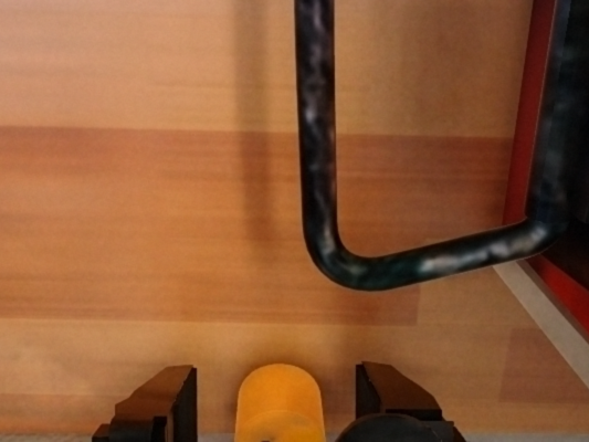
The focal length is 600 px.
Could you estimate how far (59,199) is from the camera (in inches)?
6.89

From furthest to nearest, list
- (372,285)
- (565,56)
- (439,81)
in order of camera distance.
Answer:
(439,81) → (372,285) → (565,56)

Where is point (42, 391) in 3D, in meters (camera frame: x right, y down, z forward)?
(-0.085, 0.057, 0.200)

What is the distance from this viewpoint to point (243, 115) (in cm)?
16.7

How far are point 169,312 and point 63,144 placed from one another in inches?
2.39

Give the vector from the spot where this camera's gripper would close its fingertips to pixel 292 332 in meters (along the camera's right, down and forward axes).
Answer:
(0.005, -0.022, 0.002)

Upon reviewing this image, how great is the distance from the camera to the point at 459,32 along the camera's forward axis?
0.528 ft

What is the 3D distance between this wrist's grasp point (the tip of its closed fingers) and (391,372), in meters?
0.04

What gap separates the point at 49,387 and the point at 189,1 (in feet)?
0.43

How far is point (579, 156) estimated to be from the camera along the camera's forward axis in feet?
0.41

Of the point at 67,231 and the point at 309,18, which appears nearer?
the point at 309,18

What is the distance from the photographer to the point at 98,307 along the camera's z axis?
0.19m

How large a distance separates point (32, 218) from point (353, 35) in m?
0.11

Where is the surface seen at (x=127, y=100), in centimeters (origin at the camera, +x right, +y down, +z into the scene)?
(-4.6, -3.3, 16.5)

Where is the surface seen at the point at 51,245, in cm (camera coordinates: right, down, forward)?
(-7.3, 0.8, 18.0)

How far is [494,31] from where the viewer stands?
0.16 metres

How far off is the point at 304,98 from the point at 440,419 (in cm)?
8.3

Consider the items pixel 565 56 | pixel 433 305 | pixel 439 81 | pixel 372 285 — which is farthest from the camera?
pixel 433 305

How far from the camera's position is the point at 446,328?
0.642ft

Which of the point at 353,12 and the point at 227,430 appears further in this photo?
the point at 227,430

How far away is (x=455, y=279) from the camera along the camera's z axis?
0.619 ft

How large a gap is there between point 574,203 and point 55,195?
13.6 centimetres

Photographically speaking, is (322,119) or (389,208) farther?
(389,208)

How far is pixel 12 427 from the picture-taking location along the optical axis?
0.675ft

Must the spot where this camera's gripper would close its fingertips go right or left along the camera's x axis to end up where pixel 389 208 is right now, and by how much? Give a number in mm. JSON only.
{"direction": "right", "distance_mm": 34}
